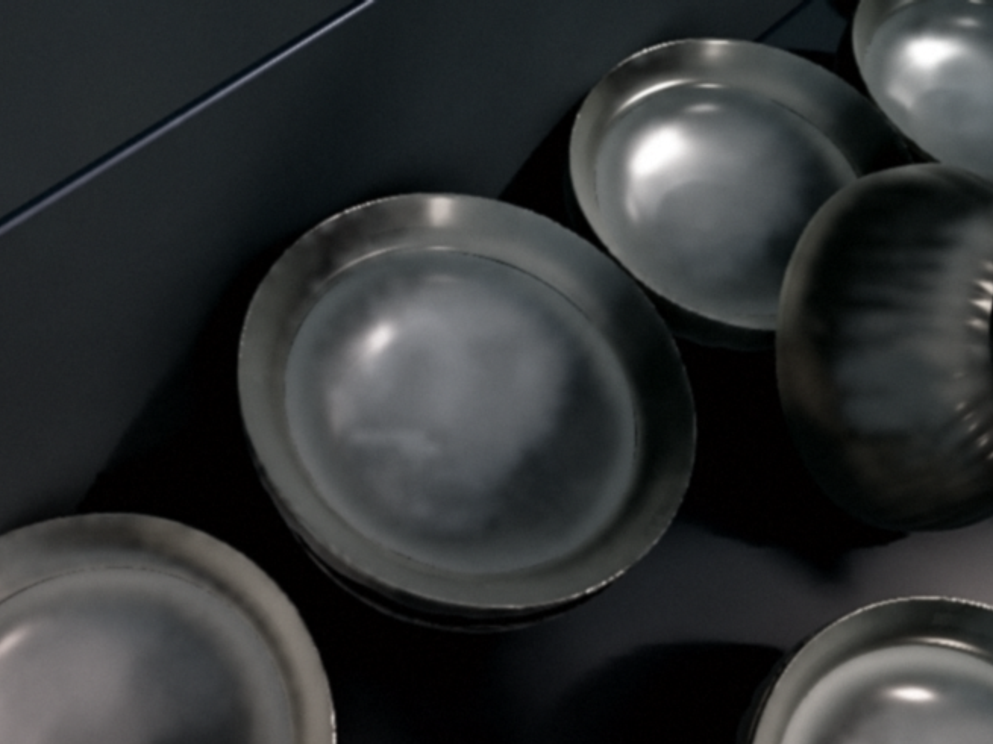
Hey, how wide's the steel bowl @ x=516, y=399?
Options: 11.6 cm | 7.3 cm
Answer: 11.6 cm
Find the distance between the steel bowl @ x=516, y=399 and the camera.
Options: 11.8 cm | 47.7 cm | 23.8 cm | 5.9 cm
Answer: 23.8 cm
